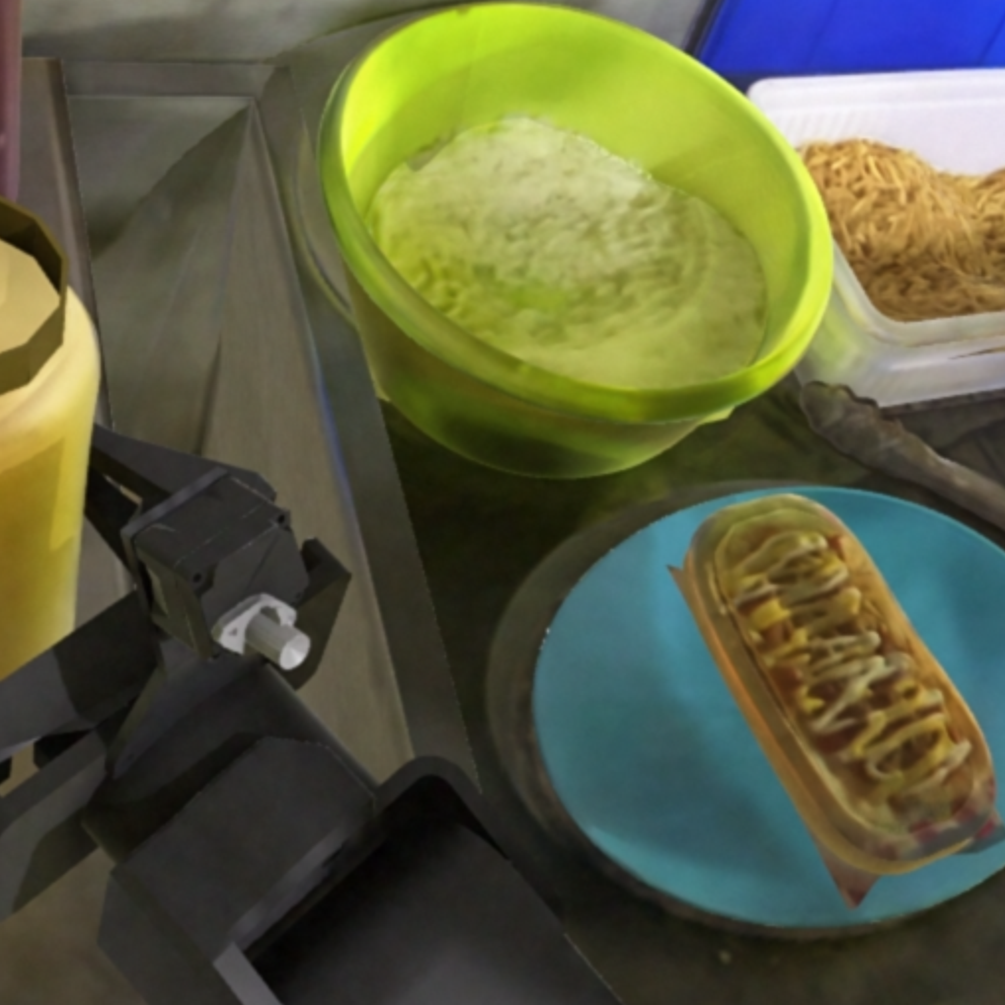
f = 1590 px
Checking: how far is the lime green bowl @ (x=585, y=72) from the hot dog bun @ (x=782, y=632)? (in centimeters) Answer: 31.2 cm
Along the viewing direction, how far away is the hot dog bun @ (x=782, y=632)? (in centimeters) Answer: 67.8 cm
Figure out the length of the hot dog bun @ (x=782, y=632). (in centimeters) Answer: 17.1 cm
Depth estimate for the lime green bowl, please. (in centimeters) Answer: 82.0 cm
